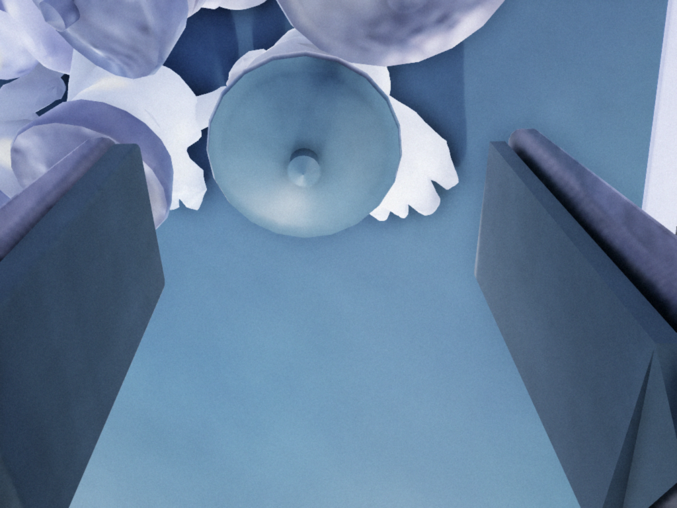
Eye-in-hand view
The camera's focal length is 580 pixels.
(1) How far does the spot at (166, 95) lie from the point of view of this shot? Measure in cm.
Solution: around 11.4 cm
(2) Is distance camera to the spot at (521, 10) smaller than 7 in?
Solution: yes
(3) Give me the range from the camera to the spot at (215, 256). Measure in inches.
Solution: around 6.2 in
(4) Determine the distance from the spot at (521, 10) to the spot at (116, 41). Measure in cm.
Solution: around 6.8 cm
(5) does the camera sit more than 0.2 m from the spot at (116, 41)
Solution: no
